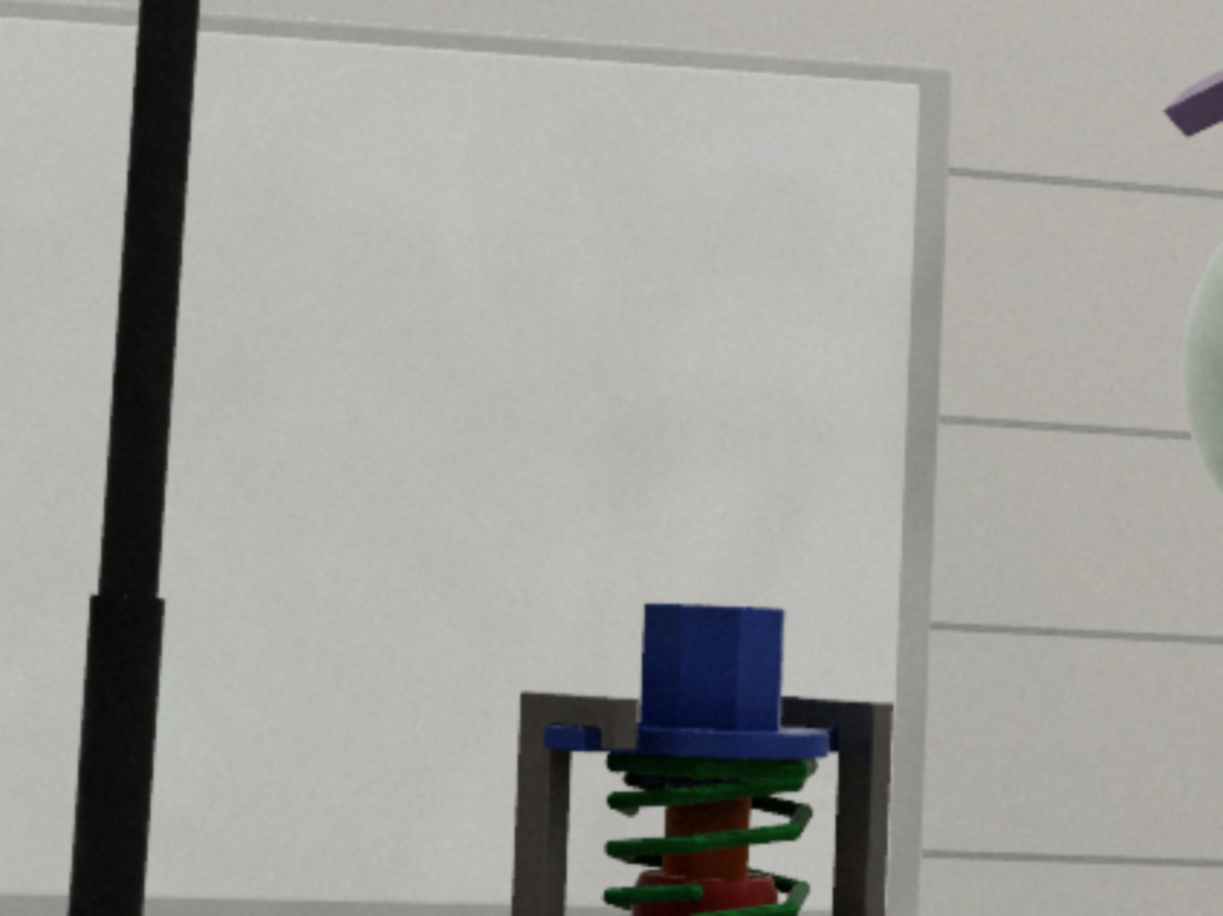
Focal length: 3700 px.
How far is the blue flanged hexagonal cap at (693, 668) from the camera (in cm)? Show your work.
True size: about 2.5 cm
Edge pixels: (690, 756), (696, 604)
Size in the image = sqrt((696 - 690)^2 + (756 - 604)^2) = 152 px
Depth = focal length * true size / size in the image = 3700 * 2.5 / 152 = 60.9 cm
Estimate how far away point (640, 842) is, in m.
0.596
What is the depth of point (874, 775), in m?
0.613
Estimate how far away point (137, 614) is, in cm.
115.3
